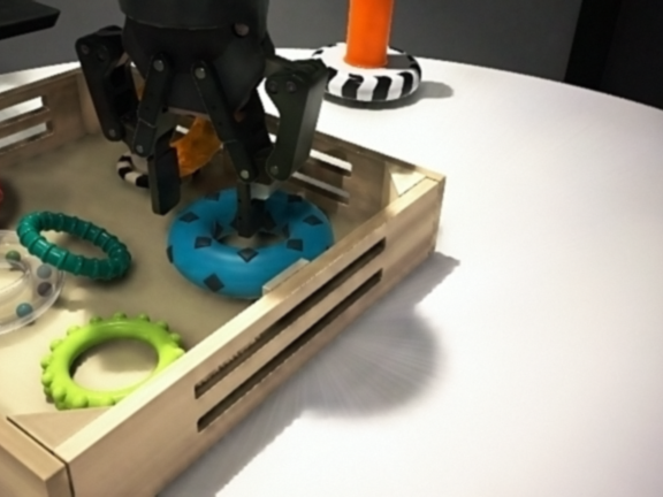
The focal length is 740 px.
Query: Of the green ring @ x=116, y=247 and the spot at pixel x=208, y=461, which has the smaller depth? Answer in a sentence.
Result: In the comparison between the green ring @ x=116, y=247 and the spot at pixel x=208, y=461, the closer to the camera is the spot at pixel x=208, y=461.
Query: Okay, the spot at pixel x=90, y=234 versus the spot at pixel x=75, y=456: which one's closer to the camera? Answer in a sentence.
Result: Between the spot at pixel x=90, y=234 and the spot at pixel x=75, y=456, the one closer to the camera is the spot at pixel x=75, y=456.
Query: What's the z-distance of the spot at pixel x=389, y=341 from the camera? Answer in a sentence.
Result: From the look of it, the spot at pixel x=389, y=341 is 0.392 meters from the camera.
Query: How far into the scene is the spot at pixel x=401, y=259, counting from the camera? Answer in a sentence.
Result: The camera sees the spot at pixel x=401, y=259 at a depth of 0.424 meters.
Query: Tell me the distance from the viewpoint to the spot at pixel x=282, y=341. Answer in a sentence.
Result: The depth at the spot at pixel x=282, y=341 is 0.343 meters.
